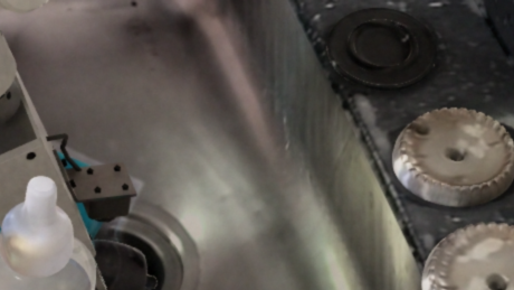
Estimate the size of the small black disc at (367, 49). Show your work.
True size ≈ 6.7 cm
Edge pixels: (327, 49), (436, 49)
Apparent size = 436 - 327 = 109 px
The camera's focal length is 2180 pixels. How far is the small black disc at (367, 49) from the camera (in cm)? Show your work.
Depth = focal length · true size / apparent size = 2180 · 6.7 / 109 = 134.0 cm
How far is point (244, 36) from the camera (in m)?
1.46
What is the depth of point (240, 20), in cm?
146.5
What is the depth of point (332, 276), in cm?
136.7
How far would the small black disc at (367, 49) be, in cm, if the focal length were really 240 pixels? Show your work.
Depth = focal length · true size / apparent size = 240 · 6.7 / 109 = 14.8 cm
